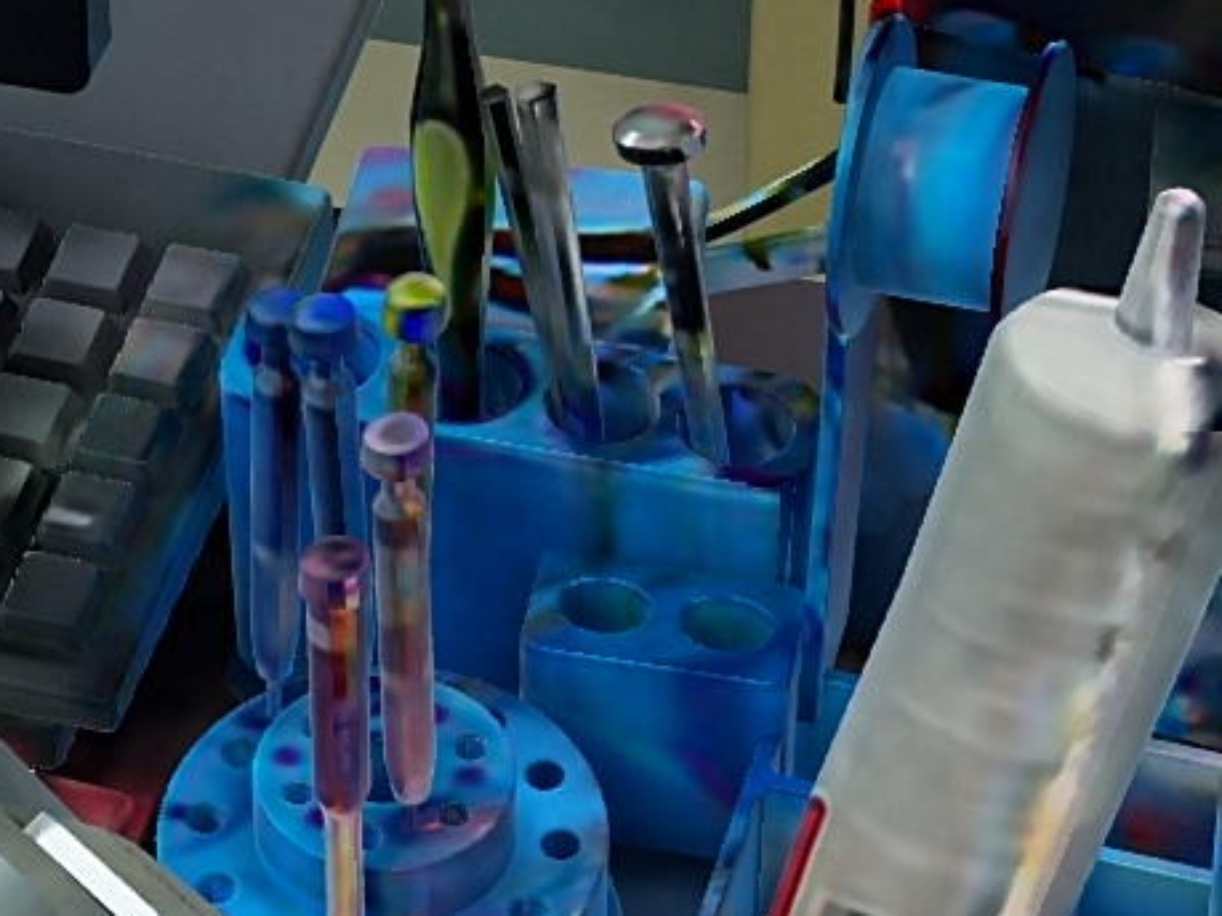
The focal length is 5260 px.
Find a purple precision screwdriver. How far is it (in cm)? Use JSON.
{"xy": [403, 501], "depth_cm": 79.9}
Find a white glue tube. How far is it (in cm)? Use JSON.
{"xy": [965, 717], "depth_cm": 80.1}
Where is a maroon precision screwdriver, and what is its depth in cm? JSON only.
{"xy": [336, 621], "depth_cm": 79.3}
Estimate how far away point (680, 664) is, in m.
0.880
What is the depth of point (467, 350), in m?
0.895
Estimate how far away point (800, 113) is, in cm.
203.5
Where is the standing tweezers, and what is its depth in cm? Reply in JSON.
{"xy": [555, 211], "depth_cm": 86.3}
